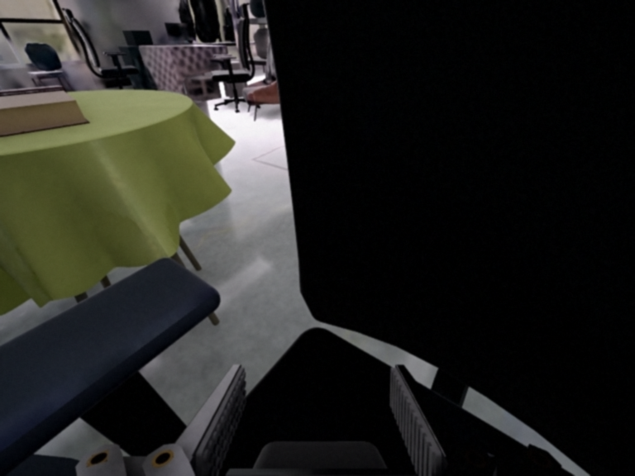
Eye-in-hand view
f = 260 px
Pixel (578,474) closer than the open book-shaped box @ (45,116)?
No
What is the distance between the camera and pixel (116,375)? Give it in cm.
18.5
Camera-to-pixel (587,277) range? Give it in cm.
19.0
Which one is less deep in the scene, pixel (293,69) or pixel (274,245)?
pixel (293,69)
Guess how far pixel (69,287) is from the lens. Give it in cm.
47.6
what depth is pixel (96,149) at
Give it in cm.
44.0
